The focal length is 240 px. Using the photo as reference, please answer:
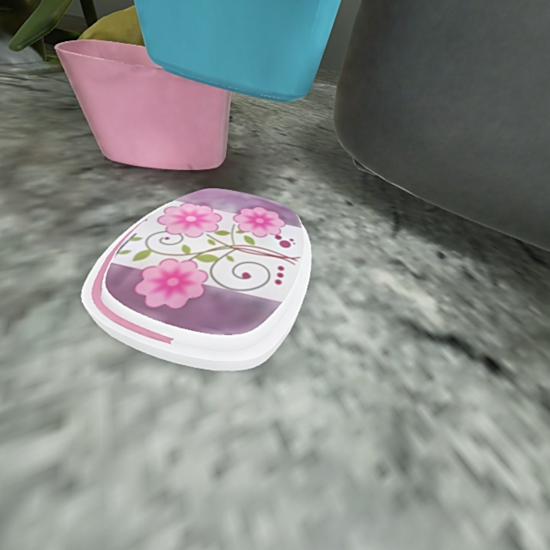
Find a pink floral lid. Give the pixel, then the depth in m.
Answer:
[210, 295], 0.145 m

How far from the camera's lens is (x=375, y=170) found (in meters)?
0.277

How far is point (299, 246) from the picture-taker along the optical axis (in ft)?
0.629

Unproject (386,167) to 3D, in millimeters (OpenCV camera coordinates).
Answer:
(119, -116, 258)

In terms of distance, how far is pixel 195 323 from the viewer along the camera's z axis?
13.1 cm

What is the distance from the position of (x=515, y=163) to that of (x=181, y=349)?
0.274 m

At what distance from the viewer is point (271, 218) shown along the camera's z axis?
0.213 m

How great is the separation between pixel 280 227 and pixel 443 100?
16.6 centimetres

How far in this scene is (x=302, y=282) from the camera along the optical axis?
7.13 inches

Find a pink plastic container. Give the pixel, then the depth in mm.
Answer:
(161, 101), 242 mm

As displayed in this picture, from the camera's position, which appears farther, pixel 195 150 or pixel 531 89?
pixel 195 150

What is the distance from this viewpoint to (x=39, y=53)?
1.875 ft

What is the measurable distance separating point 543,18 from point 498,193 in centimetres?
10.7

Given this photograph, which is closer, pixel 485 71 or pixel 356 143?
pixel 485 71

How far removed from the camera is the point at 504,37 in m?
0.161

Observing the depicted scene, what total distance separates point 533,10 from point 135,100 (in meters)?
0.312

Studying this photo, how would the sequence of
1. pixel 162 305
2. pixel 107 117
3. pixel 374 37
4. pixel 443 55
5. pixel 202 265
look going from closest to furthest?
pixel 162 305 < pixel 202 265 < pixel 443 55 < pixel 374 37 < pixel 107 117

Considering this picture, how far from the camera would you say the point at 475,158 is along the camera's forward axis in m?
0.198

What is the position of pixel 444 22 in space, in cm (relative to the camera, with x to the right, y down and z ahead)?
(12.7, -18.8, 17.9)
